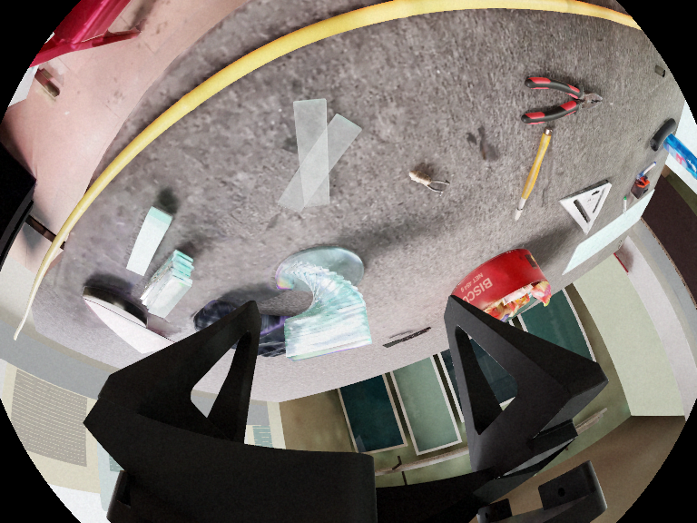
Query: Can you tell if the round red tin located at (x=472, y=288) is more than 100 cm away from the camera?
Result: no
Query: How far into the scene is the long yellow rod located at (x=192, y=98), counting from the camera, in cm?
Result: 15.1 cm
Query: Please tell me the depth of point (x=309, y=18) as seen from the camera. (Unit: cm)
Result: 13.5 cm
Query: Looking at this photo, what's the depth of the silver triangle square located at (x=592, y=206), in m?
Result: 0.399 m
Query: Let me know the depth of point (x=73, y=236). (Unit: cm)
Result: 21.1 cm
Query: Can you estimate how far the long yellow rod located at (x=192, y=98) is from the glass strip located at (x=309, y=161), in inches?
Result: 4.9 in
